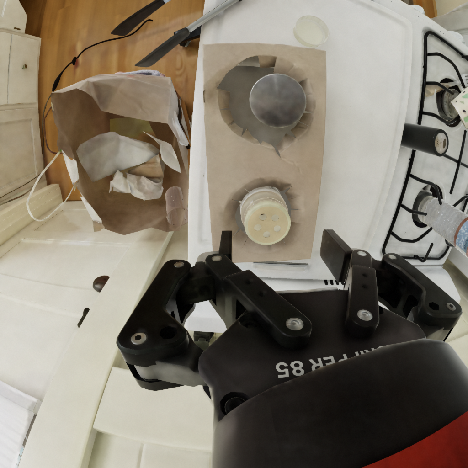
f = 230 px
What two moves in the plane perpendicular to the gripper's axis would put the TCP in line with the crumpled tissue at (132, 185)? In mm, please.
Left 256 millimeters / down 20 millimeters
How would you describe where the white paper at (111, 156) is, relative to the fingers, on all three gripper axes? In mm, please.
Left 289 millimeters / up 52 millimeters / forward 308 millimeters
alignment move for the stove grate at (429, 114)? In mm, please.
Right 289 millimeters / up 151 millimeters
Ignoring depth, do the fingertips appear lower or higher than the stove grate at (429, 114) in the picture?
Lower
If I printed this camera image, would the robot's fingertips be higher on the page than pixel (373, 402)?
Yes
